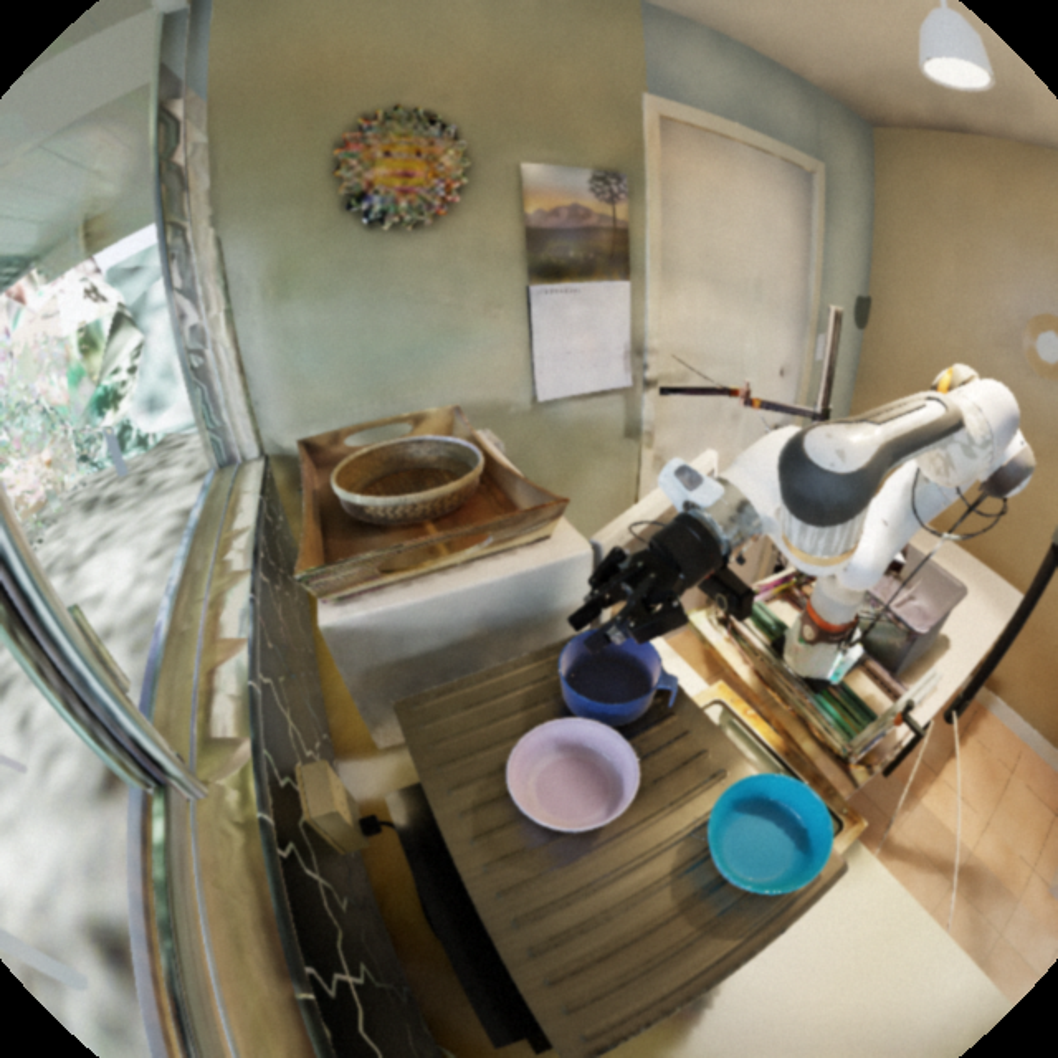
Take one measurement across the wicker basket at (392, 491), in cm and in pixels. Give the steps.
True size ≈ 22.8 cm
Opposite edges: (335, 492), (482, 467)
Size in the image = √((482 − 335)² + (492 − 467)²) = 149 px
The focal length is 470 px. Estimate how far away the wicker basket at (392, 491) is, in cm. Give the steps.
Distance from the camera = focal length × true size ÷ size in the image = 470 × 22.8 ÷ 149 = 71.9 cm
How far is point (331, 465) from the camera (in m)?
0.904
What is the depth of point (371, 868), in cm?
51.6
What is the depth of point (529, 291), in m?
1.027
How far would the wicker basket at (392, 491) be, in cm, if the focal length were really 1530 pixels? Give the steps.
Distance from the camera = focal length × true size ÷ size in the image = 1530 × 22.8 ÷ 149 = 234.1 cm
